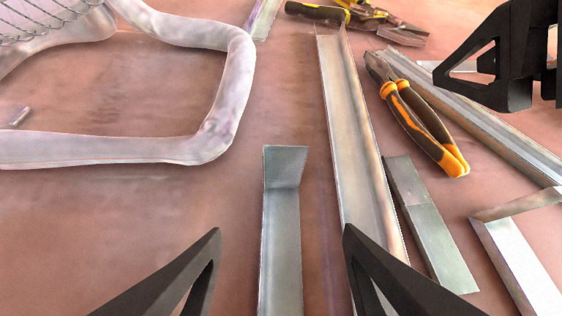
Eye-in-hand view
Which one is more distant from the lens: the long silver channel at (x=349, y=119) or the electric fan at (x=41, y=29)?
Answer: long silver channel
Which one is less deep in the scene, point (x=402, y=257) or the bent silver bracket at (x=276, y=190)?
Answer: point (x=402, y=257)
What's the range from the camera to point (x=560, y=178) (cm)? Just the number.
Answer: 22.0
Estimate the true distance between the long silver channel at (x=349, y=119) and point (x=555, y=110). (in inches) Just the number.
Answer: 10.7
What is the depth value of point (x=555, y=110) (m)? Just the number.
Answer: 0.276
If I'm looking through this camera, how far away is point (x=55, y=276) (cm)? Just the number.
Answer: 17.9
